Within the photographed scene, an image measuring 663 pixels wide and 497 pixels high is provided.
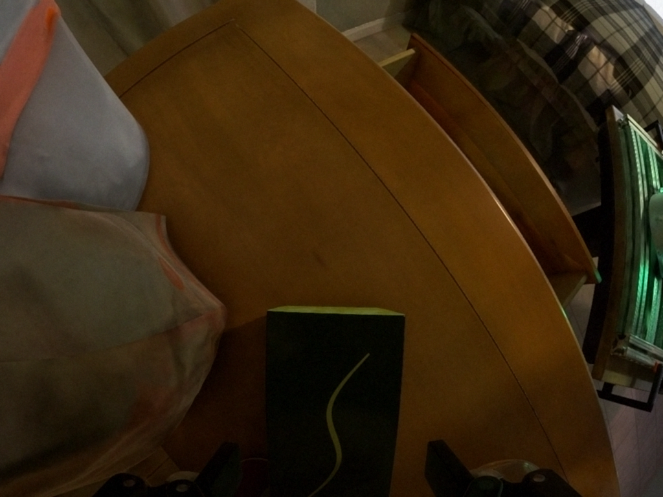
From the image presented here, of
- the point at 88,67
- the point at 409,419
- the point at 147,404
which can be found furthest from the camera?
the point at 409,419

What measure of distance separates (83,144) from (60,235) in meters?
0.09

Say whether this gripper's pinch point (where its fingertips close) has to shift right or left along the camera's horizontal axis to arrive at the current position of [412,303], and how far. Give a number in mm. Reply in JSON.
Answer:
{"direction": "right", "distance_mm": 62}

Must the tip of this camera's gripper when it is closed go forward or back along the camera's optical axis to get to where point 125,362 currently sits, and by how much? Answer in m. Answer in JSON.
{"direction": "back", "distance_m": 0.026}

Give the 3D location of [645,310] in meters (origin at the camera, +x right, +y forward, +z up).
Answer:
(0.578, 0.298, -0.115)

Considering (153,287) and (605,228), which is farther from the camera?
(605,228)

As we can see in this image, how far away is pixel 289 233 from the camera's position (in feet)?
0.73

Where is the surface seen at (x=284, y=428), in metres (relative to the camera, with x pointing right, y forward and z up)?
(-0.024, 0.125, -0.091)

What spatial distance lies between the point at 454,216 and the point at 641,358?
0.48m

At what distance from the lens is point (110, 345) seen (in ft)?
0.29

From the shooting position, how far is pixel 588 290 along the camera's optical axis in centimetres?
109.4

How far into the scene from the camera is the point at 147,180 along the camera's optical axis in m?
0.23

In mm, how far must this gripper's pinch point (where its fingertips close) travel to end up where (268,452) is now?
35

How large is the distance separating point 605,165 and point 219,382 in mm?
787

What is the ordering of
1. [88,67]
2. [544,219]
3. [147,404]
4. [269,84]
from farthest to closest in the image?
[544,219] > [269,84] > [88,67] > [147,404]

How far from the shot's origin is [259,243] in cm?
22.1

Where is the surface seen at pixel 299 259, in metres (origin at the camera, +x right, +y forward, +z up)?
(-0.024, 0.220, -0.009)

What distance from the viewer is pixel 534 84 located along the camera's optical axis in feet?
2.87

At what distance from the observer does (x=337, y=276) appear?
0.22 metres

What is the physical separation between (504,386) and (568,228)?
31.2 centimetres

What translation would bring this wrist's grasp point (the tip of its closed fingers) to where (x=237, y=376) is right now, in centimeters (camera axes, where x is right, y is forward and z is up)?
(-7.5, 8.7, -0.2)

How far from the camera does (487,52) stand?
1014 millimetres

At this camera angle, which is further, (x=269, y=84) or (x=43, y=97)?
(x=269, y=84)

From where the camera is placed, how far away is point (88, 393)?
0.205 feet

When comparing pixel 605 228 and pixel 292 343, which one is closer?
pixel 292 343

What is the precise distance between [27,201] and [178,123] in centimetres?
20.1

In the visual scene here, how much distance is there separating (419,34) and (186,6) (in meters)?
1.31
